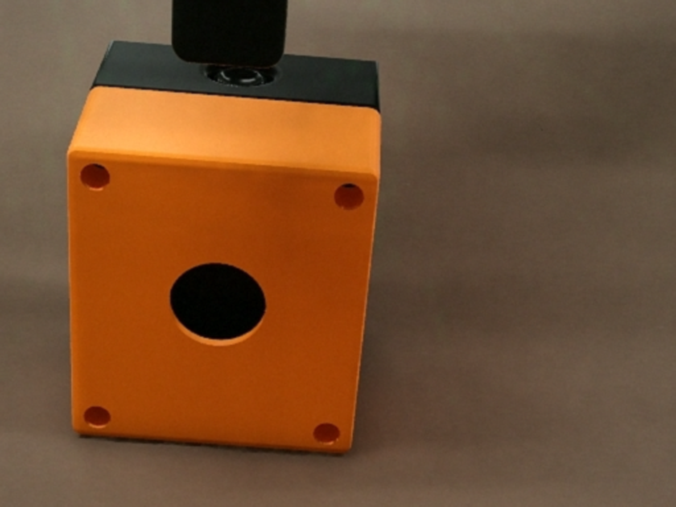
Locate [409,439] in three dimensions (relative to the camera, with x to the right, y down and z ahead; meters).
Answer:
(0.018, 0.047, 0.350)

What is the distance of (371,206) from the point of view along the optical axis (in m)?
0.306

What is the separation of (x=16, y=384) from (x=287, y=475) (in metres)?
0.076

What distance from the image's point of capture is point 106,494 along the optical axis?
0.322 m

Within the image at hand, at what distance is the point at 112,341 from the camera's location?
0.325 meters

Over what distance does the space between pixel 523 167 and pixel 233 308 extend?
14.5 centimetres

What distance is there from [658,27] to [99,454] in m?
0.385

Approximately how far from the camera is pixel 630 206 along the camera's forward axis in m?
0.471

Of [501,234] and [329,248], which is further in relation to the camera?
[501,234]

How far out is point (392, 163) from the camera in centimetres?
48.5

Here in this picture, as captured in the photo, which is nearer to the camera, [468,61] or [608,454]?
[608,454]

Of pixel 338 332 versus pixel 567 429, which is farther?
pixel 567 429

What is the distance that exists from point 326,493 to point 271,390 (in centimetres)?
2.8

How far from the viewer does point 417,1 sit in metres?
0.630

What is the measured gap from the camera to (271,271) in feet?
1.033

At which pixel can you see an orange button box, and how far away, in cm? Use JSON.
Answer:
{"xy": [198, 186], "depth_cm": 30.4}

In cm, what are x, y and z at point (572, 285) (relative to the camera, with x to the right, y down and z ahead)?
(7.1, 1.0, 42.2)

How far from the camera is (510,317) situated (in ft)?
1.323
